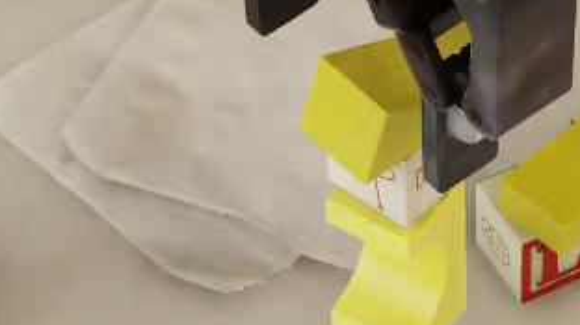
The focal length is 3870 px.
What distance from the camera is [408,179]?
108.5 cm

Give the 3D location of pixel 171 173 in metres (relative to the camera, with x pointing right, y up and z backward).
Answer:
(-0.039, -0.004, -1.270)

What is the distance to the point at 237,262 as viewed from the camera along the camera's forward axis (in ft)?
4.10

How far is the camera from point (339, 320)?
1.15m

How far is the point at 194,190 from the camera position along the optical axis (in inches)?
49.78

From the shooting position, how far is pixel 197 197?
1.26m

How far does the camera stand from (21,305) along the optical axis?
1.24 m

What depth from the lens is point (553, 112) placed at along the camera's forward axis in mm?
1289

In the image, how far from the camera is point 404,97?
1.07 meters

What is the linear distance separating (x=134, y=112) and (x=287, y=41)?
0.06m

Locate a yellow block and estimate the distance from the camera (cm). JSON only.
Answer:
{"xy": [383, 301], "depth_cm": 114.6}

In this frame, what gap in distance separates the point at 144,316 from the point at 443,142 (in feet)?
0.77

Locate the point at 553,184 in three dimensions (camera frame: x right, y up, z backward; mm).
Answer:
(82, -7, -1209)

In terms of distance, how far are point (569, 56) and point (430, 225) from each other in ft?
0.42

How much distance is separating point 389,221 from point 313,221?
0.501 ft
